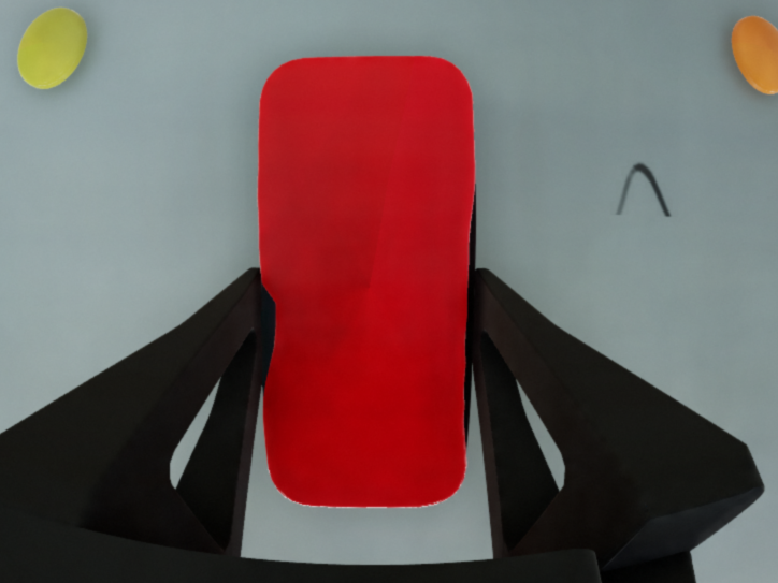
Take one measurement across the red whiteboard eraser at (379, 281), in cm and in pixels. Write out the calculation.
Real size ≈ 4.8 cm
Edge pixels: (261, 281), (474, 281)
Size in pixels = 474 - 261 = 213 px
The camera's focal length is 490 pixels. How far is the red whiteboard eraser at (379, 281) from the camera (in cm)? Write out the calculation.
Depth = focal length * real size / size in pixels = 490 * 4.8 / 213 = 11.0 cm
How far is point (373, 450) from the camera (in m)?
0.106
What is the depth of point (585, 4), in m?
0.125
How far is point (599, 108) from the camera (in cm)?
12.5
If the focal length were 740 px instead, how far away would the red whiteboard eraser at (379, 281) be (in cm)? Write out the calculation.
Depth = focal length * real size / size in pixels = 740 * 4.8 / 213 = 16.7 cm
